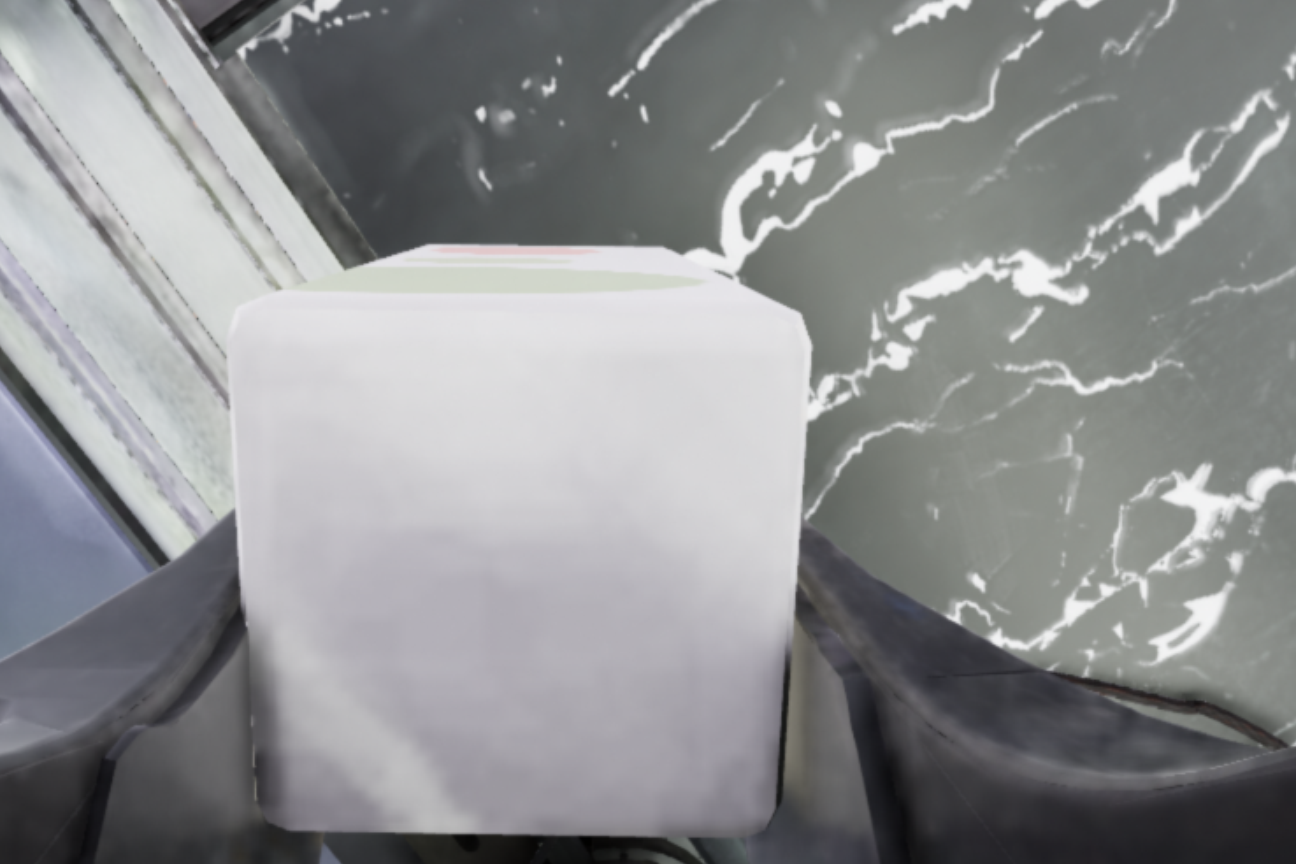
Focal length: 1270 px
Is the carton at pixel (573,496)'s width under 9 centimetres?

Yes

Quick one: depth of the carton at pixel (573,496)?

I'd estimate 9.5 centimetres.

